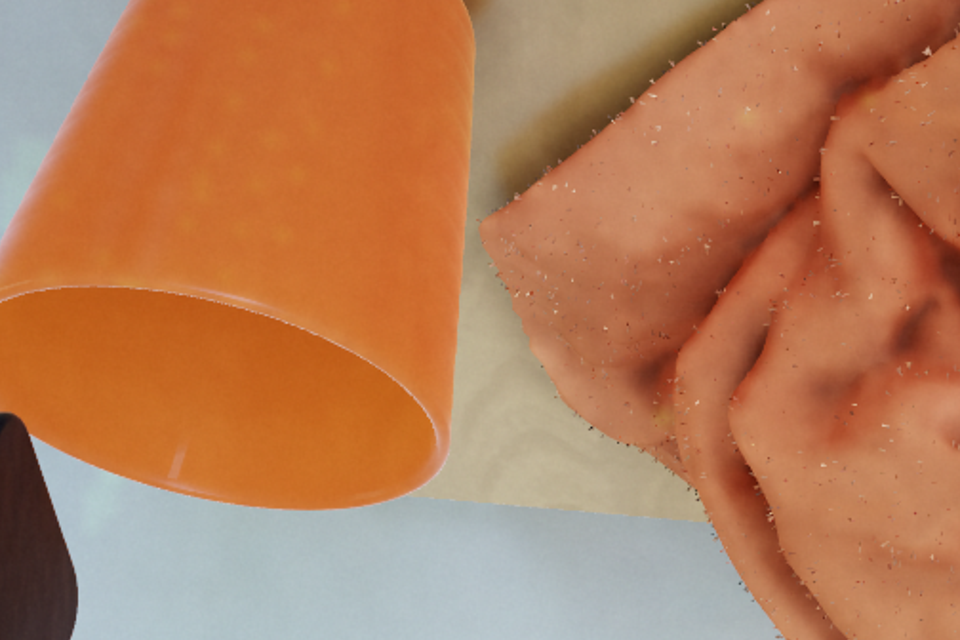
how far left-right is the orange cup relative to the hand Left: 63 millimetres
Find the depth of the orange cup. 237 millimetres
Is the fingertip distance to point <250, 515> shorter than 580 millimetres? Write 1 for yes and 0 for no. 1
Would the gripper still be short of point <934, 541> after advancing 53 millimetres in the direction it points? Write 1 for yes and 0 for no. 1
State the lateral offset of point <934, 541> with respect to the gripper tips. Right: 50 millimetres
